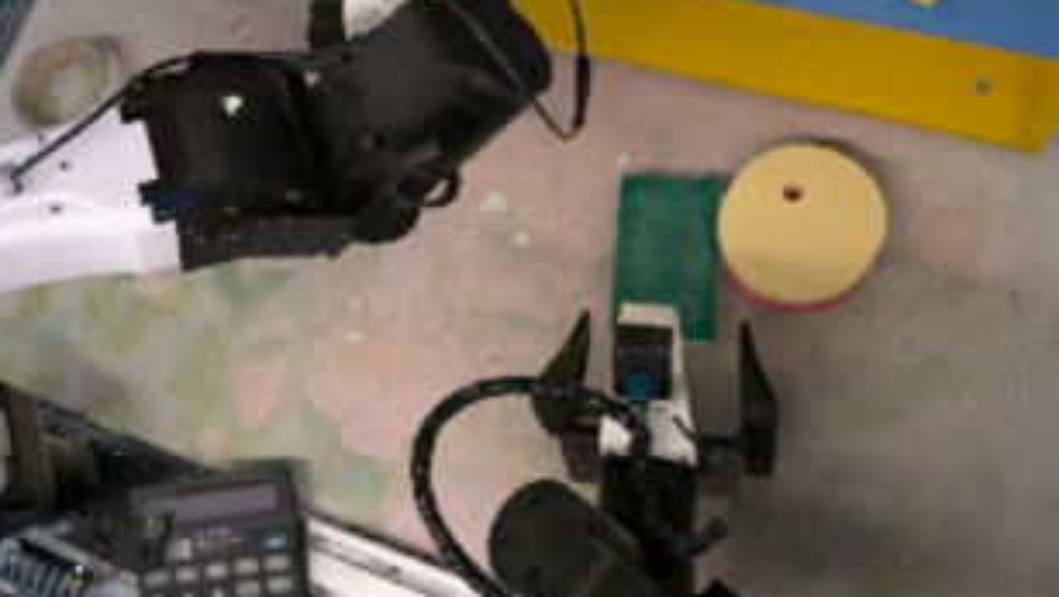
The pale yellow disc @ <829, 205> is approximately 99 mm in width.
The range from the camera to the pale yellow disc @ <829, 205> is 701 mm.
